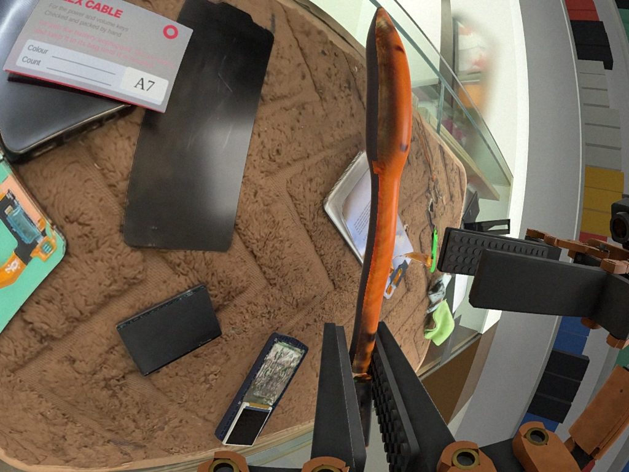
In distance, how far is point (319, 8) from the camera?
212mm

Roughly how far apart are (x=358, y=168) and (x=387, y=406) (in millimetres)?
227

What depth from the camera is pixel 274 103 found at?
0.663 ft

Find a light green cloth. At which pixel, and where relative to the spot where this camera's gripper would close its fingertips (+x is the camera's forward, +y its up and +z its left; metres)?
(440, 313), offset (0.368, -0.090, -0.204)

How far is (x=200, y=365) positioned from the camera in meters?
0.195

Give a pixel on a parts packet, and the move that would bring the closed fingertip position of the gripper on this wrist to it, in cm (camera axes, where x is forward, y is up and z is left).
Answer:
[74, 56], offset (-1.8, 13.3, 13.4)

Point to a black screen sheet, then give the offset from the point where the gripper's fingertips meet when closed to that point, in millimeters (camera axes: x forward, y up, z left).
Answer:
(172, 187), offset (50, 73, 100)

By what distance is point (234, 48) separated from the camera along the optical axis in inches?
6.69

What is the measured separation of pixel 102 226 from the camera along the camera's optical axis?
0.138 meters

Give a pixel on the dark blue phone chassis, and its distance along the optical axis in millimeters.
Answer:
[238, 401], 213 millimeters

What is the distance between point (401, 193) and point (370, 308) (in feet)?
0.880

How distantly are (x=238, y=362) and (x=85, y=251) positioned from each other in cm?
14.1

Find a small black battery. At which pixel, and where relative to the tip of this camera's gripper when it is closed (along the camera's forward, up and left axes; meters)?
[169,336], offset (0.058, -0.020, 0.109)

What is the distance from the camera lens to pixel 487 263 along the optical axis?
3.66 inches

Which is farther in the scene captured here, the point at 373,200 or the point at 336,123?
the point at 336,123

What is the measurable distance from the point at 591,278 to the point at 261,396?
0.246m

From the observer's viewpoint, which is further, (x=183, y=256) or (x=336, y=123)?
(x=336, y=123)

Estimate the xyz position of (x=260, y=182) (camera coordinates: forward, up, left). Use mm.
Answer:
(207, 37, 38)

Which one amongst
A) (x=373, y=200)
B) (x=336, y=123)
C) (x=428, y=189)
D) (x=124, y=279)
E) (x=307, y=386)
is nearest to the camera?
(x=373, y=200)

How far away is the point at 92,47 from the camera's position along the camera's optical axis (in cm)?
10.1

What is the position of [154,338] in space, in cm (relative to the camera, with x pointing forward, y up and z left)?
(16.4, -6.5, 10.1)

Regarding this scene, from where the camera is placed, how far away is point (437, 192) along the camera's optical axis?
0.414 m
